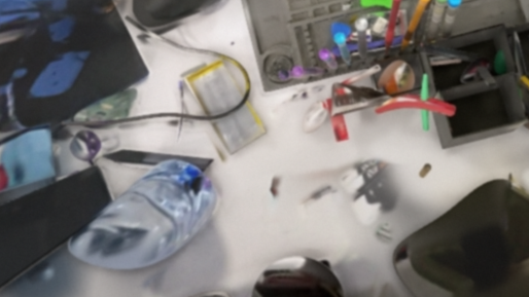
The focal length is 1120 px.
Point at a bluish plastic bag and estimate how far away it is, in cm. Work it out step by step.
Location: (163, 215)
Edges: (99, 266), (204, 173)
Apparent span = √((204 - 99)² + (266 - 173)²) = 140 px
True span ≈ 15.1 cm
Depth = focal length · true span / apparent span = 1120 · 15.1 / 140 = 120.8 cm
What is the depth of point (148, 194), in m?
1.22
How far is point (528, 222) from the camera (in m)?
1.21
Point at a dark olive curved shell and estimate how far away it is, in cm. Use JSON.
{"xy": [495, 256], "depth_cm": 120.3}
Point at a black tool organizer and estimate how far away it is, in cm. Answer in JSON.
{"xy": [469, 79], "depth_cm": 120.2}
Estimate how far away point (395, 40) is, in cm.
125.3
